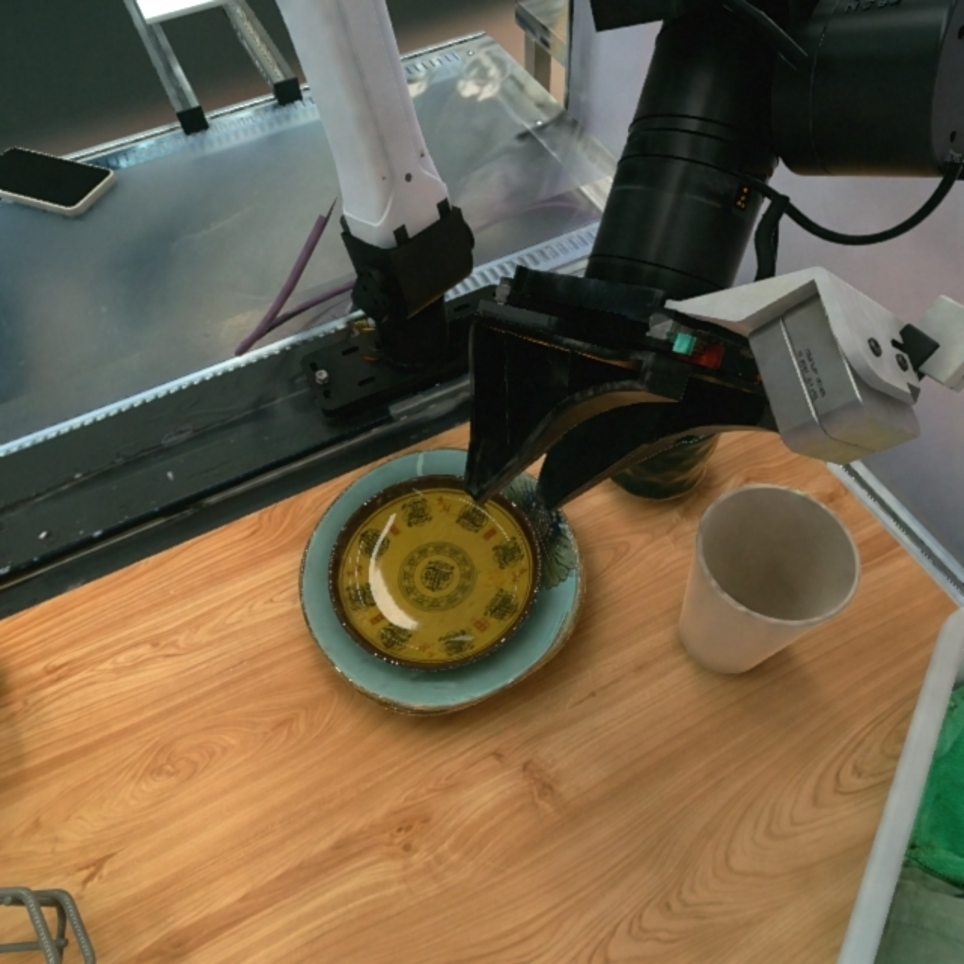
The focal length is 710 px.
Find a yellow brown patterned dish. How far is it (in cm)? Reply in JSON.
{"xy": [479, 588], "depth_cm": 50.2}
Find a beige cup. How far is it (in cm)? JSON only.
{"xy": [806, 553], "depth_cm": 43.3}
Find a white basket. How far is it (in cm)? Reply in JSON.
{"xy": [922, 741], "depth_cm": 36.2}
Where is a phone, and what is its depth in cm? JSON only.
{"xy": [24, 172], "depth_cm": 81.5}
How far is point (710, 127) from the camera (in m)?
0.243
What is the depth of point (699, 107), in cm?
24.3
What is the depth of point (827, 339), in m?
0.194
